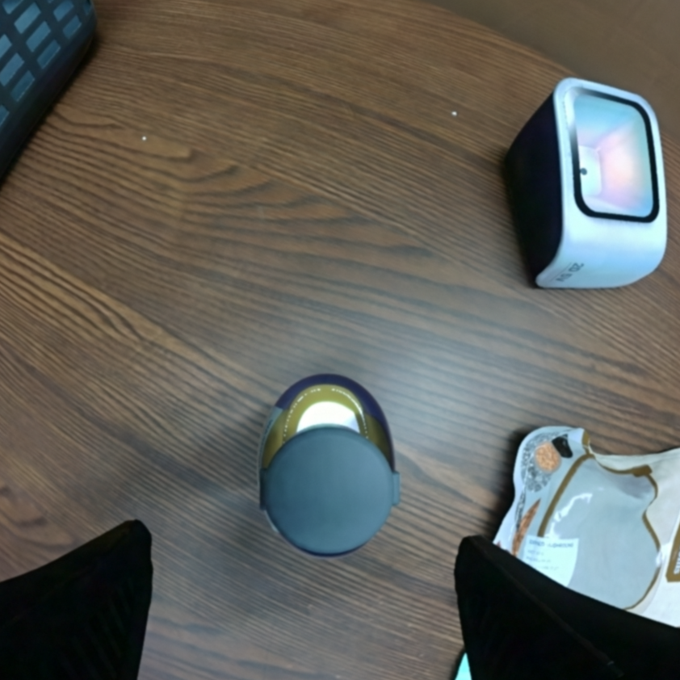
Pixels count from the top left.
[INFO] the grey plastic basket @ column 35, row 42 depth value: 10.6 in
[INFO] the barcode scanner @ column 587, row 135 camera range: 9.1 in
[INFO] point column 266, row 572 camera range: 9.2 in
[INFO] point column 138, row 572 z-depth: 3.1 in
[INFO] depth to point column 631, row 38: 9.4 in
